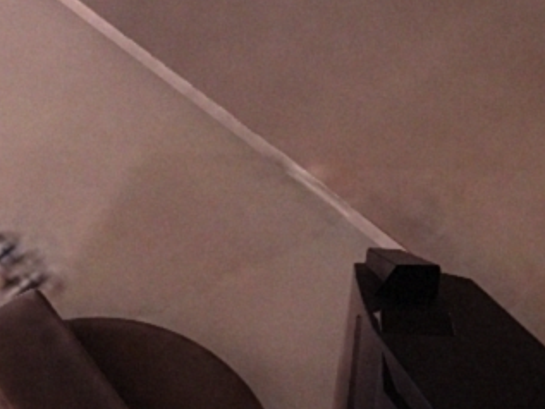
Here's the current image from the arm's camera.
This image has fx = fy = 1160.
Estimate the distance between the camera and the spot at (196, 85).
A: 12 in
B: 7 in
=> B
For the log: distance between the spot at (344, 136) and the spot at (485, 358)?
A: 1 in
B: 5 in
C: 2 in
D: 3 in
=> D
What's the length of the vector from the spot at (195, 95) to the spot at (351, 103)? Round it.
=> 1 in
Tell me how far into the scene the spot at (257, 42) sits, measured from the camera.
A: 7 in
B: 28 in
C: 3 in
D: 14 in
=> A
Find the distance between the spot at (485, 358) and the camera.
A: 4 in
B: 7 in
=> A
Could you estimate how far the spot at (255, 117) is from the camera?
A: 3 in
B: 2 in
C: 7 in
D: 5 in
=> C
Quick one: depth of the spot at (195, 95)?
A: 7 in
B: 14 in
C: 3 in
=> A
